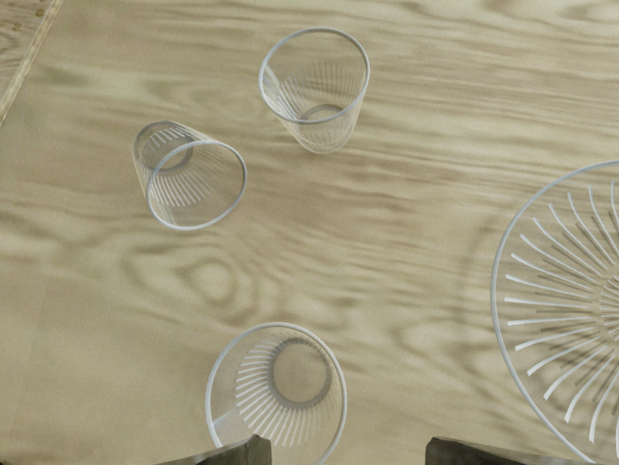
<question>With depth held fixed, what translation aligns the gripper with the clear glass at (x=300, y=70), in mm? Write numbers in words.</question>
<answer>Left: thirty millimetres, up: one hundred sixty-two millimetres</answer>
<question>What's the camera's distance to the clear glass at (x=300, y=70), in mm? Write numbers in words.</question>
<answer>Two hundred seventy-six millimetres</answer>
